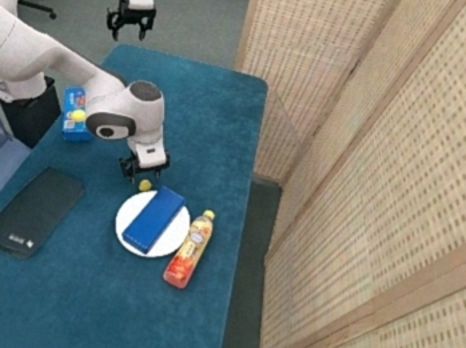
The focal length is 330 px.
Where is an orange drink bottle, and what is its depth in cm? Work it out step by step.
Position in the image: (184, 256)
Edge pixels: (172, 283), (206, 215)
Size in pixels = sqrt((206 - 172)^2 + (283 - 215)^2) = 76 px
Real size ≈ 19.7 cm
Distance from the camera = focal length * real size / size in pixels = 330 * 19.7 / 76 = 85.5 cm
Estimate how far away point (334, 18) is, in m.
1.25
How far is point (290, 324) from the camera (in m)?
1.15
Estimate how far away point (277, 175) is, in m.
1.98
